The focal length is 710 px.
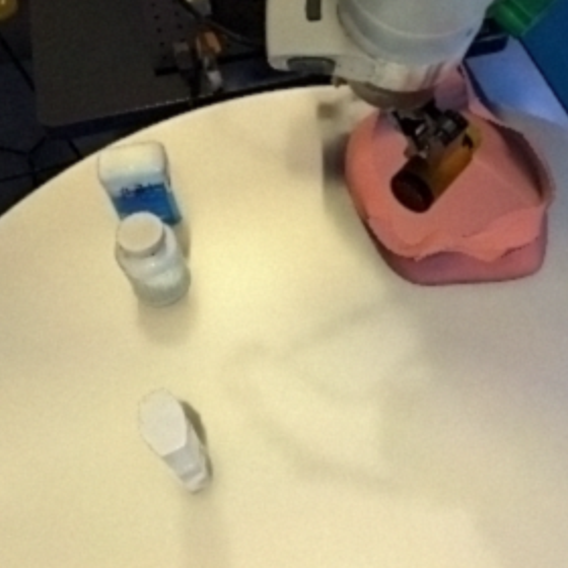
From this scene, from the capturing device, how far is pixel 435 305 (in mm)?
667

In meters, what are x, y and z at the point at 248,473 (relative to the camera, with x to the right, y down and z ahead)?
(-0.025, 0.152, 0.612)

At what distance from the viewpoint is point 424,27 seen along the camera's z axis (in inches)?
13.44

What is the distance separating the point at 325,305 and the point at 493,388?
171 millimetres

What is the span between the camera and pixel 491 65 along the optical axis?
2268mm

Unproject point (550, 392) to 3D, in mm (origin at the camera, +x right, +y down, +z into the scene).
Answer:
(238, 94, 618)

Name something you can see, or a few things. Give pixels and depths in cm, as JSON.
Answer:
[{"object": "white pill bottle", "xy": [169, 282], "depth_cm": 65.6}]

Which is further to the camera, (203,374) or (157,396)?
(203,374)

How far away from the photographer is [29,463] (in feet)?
2.08

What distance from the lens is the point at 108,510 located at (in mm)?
610

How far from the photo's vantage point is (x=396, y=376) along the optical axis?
0.64m

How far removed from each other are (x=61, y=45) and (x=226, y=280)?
0.41 meters

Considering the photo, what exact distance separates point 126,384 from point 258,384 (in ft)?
0.38

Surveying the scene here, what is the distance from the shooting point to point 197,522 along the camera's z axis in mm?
598

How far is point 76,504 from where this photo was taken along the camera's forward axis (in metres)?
0.61

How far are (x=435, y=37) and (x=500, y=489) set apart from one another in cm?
38.6

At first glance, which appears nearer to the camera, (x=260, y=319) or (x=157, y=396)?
(x=157, y=396)
